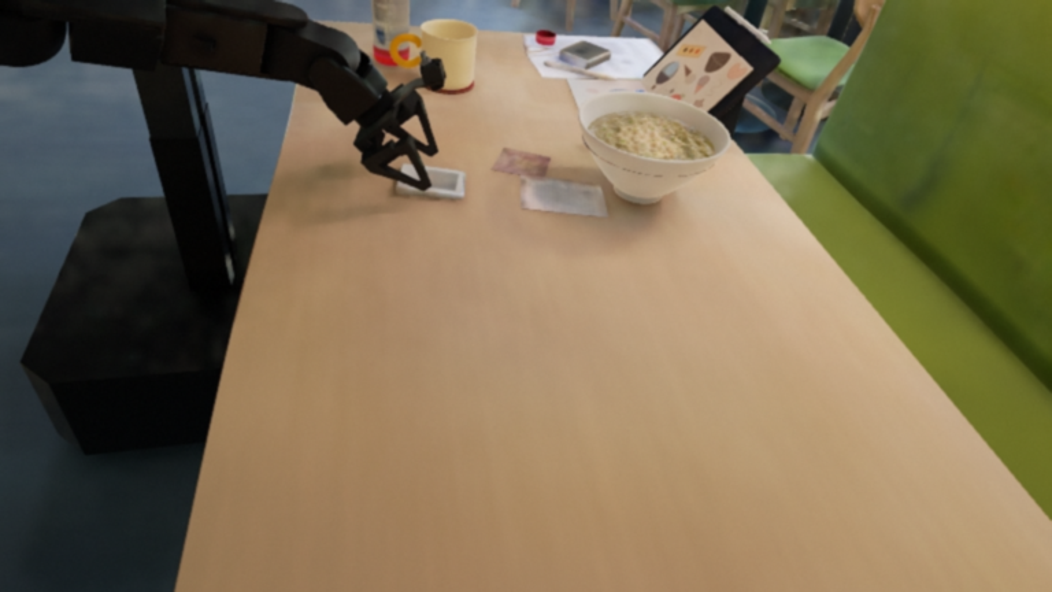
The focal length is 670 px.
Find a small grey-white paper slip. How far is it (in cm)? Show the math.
Position in the image: (539, 193)
Opposite edges: (520, 191), (605, 200)
Size in the image = √((605 − 520)² + (200 − 191)²) = 85 px
Actual size ≈ 11.8 cm
Depth = focal length × actual size ÷ size in the image = 670 × 11.8 ÷ 85 = 93.0 cm
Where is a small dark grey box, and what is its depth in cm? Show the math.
Position in the image: (584, 51)
Opposite edges: (563, 48), (603, 61)
Size in the image = √((603 − 563)² + (61 − 48)²) = 42 px
Actual size ≈ 8.3 cm
Depth = focal length × actual size ÷ size in the image = 670 × 8.3 ÷ 42 = 132.4 cm
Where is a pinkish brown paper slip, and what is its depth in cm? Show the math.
Position in the image: (541, 162)
Opposite edges: (497, 158), (547, 168)
Size in the image = √((547 − 497)² + (168 − 158)²) = 51 px
Actual size ≈ 7.6 cm
Depth = focal length × actual size ÷ size in the image = 670 × 7.6 ÷ 51 = 99.8 cm
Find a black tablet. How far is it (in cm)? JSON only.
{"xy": [758, 55], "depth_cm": 106.7}
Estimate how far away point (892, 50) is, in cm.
150.9
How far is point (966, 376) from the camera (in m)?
1.17
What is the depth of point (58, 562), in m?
1.20
